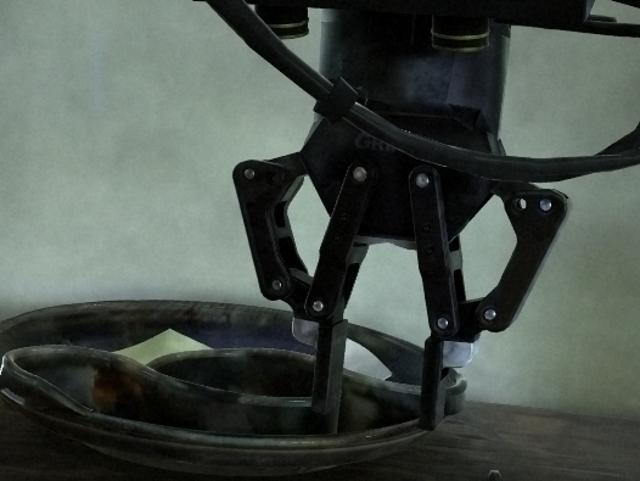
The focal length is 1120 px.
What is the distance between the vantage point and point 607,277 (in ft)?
2.60

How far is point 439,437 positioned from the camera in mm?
683

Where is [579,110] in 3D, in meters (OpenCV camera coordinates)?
(0.180, -0.090, 0.783)

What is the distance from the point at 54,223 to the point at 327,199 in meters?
0.40

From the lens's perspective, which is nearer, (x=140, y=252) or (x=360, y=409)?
(x=360, y=409)

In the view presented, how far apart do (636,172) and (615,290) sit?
0.08 m

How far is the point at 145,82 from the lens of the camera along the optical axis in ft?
2.59

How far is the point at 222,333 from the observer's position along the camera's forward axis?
77.0 centimetres

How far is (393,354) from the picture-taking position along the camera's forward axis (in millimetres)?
723

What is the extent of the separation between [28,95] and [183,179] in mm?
125

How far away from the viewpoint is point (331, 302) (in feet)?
1.49

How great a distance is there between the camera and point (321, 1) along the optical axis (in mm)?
365

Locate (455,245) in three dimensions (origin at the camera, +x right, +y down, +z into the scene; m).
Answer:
(0.056, 0.002, 0.464)

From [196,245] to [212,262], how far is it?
17mm

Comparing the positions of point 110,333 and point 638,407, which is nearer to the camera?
point 110,333

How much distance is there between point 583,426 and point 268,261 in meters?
0.36

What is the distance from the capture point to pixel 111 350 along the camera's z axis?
2.391 feet

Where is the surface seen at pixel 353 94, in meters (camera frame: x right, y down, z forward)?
(0.008, -0.034, 0.259)

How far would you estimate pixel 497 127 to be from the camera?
1.441 feet

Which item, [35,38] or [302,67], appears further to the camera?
[35,38]

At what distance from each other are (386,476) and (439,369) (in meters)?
0.16

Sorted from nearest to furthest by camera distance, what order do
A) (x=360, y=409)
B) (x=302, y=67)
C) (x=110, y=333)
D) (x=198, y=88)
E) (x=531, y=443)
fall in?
(x=302, y=67) < (x=360, y=409) < (x=531, y=443) < (x=110, y=333) < (x=198, y=88)

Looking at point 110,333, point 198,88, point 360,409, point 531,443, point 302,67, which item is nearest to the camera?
point 302,67
